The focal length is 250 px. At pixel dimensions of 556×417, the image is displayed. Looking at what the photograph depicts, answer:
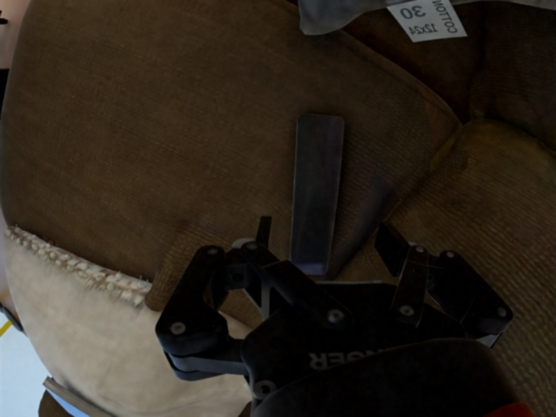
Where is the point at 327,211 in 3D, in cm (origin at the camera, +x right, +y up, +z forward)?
(4.3, -0.2, 20.8)

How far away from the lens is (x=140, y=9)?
0.15 metres

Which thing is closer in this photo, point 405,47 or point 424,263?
point 424,263

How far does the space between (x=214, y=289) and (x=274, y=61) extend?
6.85 inches

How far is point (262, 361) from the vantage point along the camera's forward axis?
0.198ft

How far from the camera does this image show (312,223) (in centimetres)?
21.3

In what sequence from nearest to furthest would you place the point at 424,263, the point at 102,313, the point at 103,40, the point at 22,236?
the point at 424,263 → the point at 103,40 → the point at 102,313 → the point at 22,236

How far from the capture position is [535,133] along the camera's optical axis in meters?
0.14

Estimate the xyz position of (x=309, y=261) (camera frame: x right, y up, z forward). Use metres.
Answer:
(0.030, -0.050, 0.227)

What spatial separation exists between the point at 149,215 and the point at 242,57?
0.605 ft

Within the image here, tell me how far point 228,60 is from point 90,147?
17.8cm

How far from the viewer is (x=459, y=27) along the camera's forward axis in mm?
87

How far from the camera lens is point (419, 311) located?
0.225 feet

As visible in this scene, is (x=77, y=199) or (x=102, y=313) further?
(x=77, y=199)

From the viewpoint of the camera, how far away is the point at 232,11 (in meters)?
0.16

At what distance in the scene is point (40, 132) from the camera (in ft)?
0.62

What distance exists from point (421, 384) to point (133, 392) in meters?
0.28
